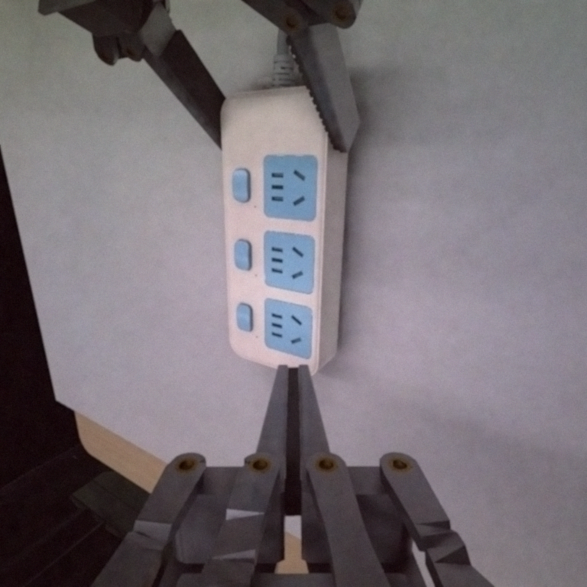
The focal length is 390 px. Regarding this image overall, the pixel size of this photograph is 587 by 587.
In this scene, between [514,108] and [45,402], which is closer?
[514,108]

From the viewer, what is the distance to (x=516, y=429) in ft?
0.721

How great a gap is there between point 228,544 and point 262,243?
0.172 meters

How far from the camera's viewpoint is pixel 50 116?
0.376m

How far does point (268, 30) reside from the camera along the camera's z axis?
0.235 meters

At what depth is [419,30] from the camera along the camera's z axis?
19.3 centimetres

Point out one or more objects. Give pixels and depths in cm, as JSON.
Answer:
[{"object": "white power strip", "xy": [284, 280], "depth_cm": 23.1}]

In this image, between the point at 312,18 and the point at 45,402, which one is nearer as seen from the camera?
the point at 312,18

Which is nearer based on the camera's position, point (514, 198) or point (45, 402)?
point (514, 198)

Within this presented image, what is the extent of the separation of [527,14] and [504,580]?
31.5 cm

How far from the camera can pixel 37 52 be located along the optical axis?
360mm

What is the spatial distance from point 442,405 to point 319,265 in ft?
0.381

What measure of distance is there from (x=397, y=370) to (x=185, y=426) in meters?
0.241

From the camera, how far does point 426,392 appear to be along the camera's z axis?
0.243 m

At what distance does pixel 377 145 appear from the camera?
0.718 feet

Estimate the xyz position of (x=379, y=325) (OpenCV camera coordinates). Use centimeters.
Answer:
(5.4, 2.1, 24.8)

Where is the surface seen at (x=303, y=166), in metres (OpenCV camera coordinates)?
(0.005, -0.067, 0.205)

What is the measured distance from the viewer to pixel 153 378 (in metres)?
0.401
